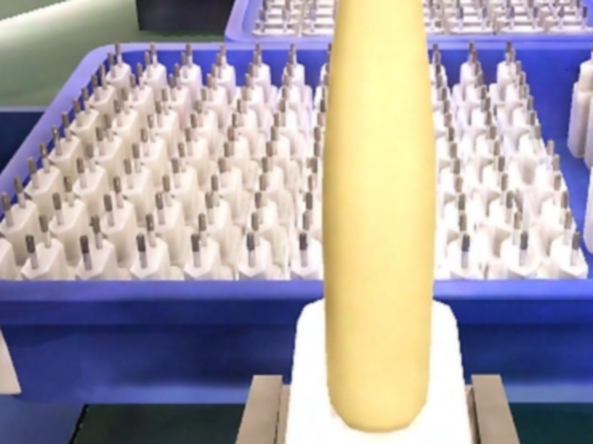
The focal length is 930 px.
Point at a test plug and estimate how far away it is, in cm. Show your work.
Location: (371, 290)
Endpoints: (325, 126), (434, 126)
Size in pixels = 434 − 325 = 109 px
Physical size ≈ 1.2 cm
Depth = focal length × physical size / size in pixels = 930 × 1.2 / 109 = 10.2 cm
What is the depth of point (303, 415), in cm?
12.3
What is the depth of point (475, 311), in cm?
43.6
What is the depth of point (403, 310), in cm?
11.0
